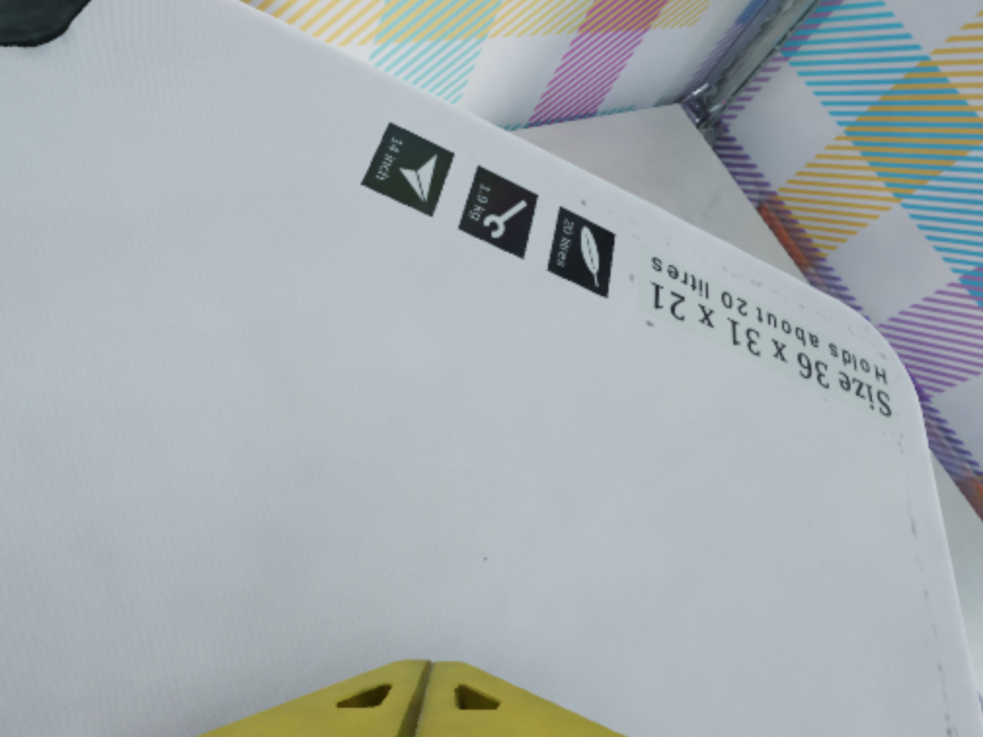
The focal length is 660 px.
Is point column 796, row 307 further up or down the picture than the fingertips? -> up
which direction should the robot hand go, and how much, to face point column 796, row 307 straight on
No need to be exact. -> 0.11 m right, then 0.01 m up
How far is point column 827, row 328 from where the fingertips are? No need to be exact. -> roughly 0.20 m
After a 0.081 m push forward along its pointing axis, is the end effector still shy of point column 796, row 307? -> yep
